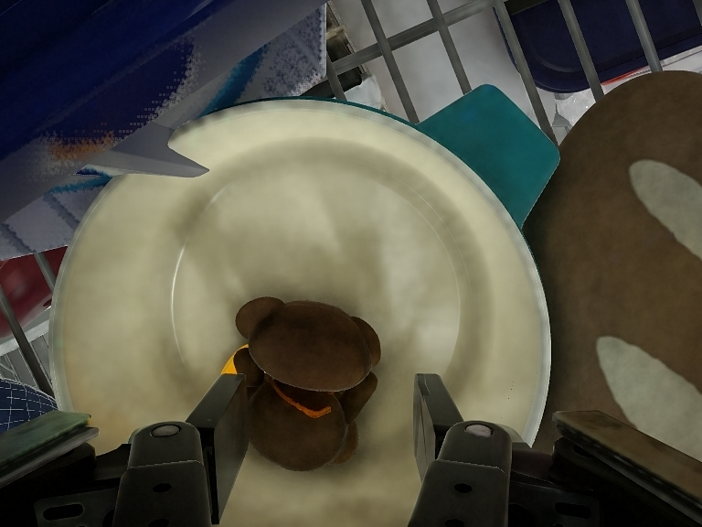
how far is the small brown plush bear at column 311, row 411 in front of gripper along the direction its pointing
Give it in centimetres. 1.1
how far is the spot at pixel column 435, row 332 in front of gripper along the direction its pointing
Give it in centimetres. 4.1
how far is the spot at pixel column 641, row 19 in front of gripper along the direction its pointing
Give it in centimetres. 4.2
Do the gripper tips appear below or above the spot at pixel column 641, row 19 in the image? below
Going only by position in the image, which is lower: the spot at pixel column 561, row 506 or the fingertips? the spot at pixel column 561, row 506
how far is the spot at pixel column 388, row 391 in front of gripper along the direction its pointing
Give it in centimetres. 4.1
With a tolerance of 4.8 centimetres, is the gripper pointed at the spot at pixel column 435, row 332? yes
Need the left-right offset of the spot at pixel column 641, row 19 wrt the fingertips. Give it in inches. right by 3.9
